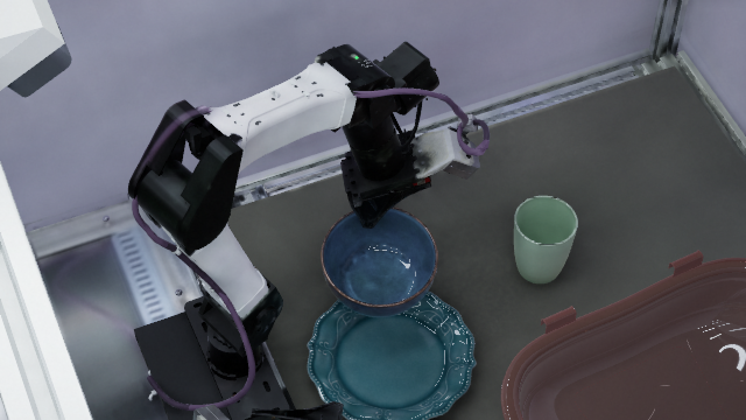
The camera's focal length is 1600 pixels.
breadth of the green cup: 0.07 m.
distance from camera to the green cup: 2.06 m.
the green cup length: 0.12 m.
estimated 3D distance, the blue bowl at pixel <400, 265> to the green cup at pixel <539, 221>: 0.20 m.
